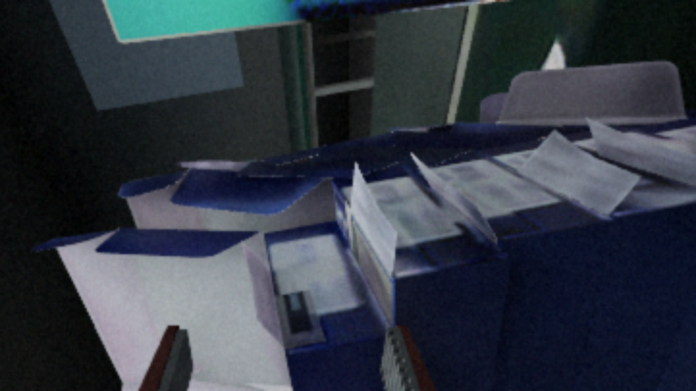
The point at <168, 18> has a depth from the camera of 339 millimetres.
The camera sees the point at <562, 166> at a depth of 207 millimetres.
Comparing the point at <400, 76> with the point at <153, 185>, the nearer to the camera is the point at <153, 185>.
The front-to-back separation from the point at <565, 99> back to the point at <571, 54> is 203 millimetres.
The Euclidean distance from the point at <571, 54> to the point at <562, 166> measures 349 millimetres.
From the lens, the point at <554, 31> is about 532 millimetres away.
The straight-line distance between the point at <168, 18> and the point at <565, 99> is 278 millimetres.
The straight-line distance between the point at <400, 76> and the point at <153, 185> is 804 millimetres.
